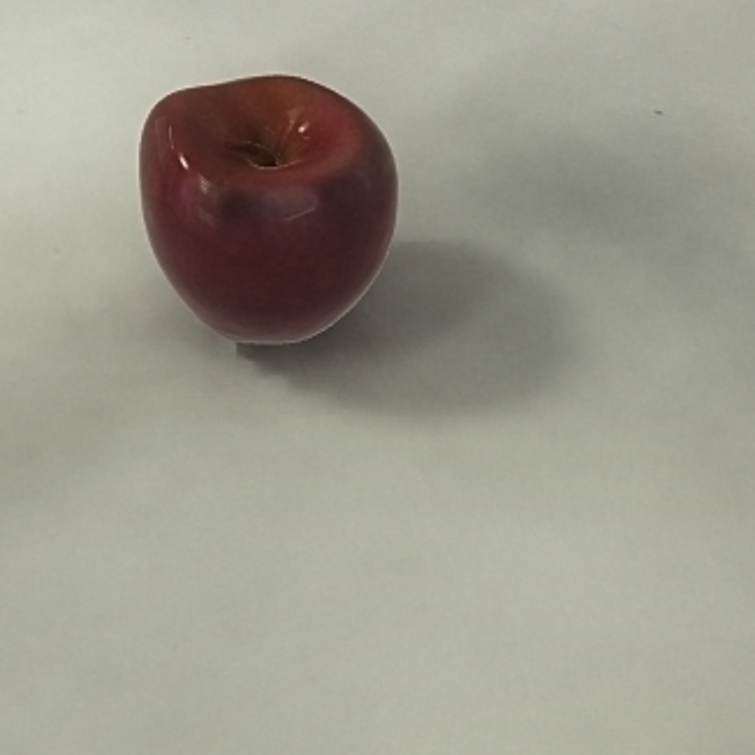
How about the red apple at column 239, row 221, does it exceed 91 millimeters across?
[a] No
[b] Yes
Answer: a
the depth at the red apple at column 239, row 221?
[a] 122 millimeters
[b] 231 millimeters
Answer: b
